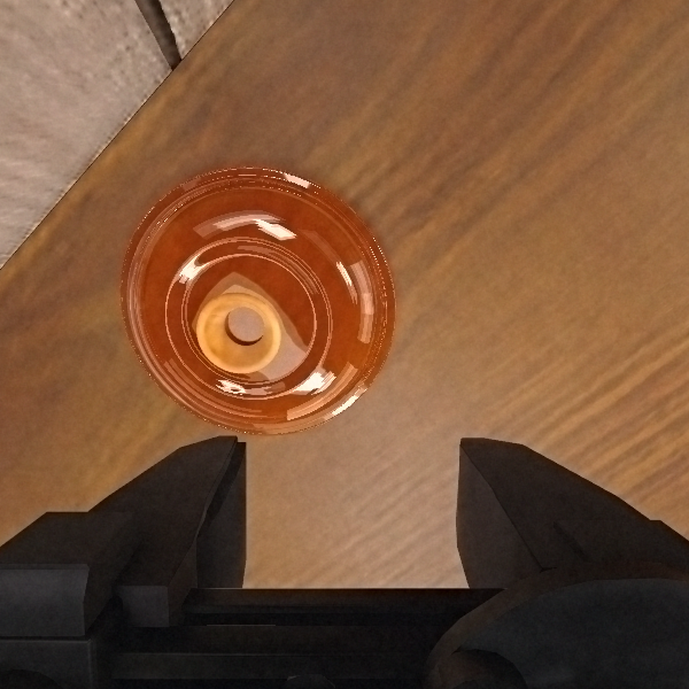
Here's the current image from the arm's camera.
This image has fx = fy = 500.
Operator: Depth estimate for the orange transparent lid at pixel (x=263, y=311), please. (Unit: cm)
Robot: The orange transparent lid at pixel (x=263, y=311) sits about 13.4cm away.
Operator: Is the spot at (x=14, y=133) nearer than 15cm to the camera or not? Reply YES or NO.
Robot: YES.
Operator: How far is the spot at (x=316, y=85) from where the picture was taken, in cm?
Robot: It's about 14.0cm away.
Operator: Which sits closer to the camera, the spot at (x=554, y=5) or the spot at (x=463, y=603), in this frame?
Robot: The spot at (x=463, y=603), by the look of it.
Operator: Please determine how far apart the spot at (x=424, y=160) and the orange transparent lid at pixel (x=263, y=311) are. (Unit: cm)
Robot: ~6.4cm
